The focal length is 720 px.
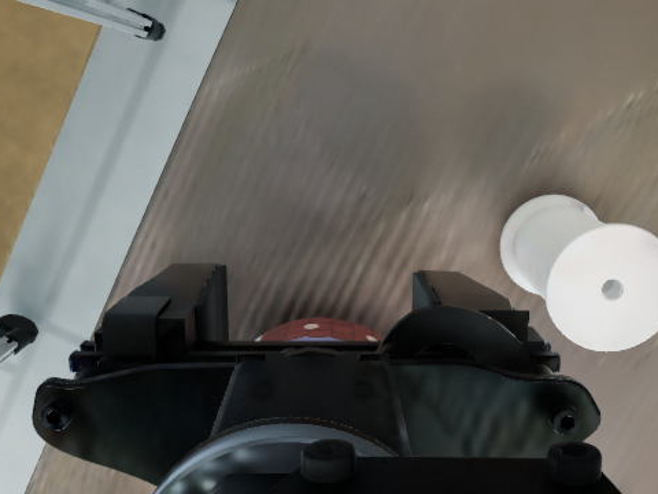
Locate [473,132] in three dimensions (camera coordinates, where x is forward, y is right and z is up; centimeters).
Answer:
(20.8, 4.2, 3.3)

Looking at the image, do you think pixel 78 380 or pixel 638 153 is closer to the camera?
pixel 78 380

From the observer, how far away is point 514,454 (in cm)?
13.2

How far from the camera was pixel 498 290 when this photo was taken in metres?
0.22

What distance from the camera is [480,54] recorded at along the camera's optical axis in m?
0.20

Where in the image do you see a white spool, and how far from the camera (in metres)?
(628, 272), 0.164 metres

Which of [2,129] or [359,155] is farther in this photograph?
[2,129]

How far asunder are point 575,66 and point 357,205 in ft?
0.24

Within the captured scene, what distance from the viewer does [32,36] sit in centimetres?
73.5

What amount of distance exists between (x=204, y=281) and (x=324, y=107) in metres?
0.07

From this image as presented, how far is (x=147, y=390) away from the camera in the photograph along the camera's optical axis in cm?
13.0

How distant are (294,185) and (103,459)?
0.10m

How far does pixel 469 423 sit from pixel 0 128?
2.431 feet

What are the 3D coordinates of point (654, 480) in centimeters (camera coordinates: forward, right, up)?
(23.1, 10.5, -7.5)

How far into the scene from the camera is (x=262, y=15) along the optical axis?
0.20 metres

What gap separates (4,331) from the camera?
0.93 meters

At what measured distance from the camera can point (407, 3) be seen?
0.20 m

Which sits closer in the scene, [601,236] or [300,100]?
[601,236]
